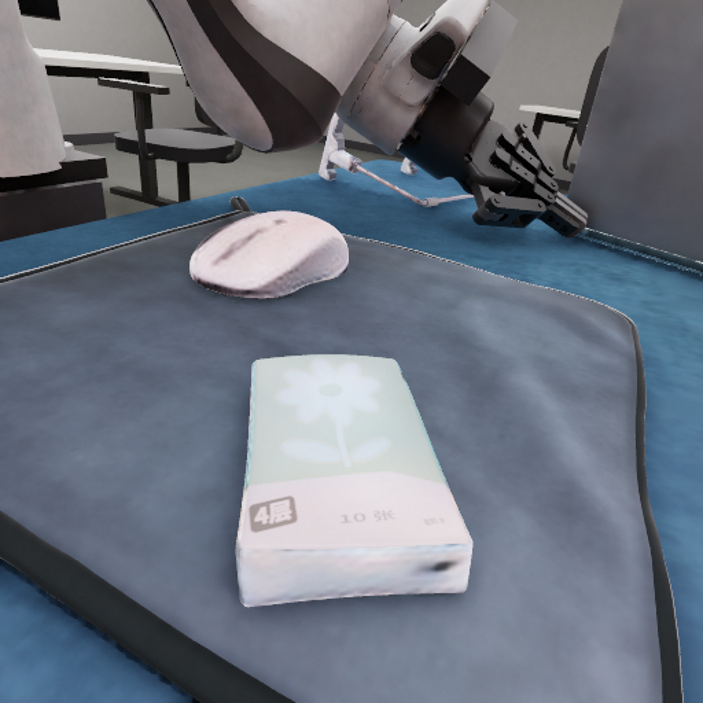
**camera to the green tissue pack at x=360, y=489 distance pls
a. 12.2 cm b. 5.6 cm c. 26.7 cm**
a

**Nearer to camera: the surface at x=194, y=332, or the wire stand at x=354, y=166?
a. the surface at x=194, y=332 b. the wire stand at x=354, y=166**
a

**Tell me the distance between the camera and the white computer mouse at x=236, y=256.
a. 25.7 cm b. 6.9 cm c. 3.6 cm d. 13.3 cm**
a

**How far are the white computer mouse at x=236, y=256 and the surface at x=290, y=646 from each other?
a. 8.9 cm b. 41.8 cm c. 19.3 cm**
c

